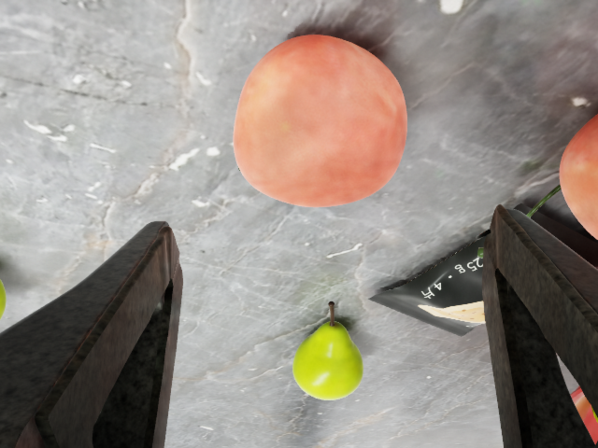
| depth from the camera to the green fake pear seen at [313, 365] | 30.5 centimetres |
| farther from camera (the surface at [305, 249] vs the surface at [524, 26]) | the surface at [305, 249] |
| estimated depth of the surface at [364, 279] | 28.8 centimetres |
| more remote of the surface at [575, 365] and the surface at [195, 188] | the surface at [195, 188] |
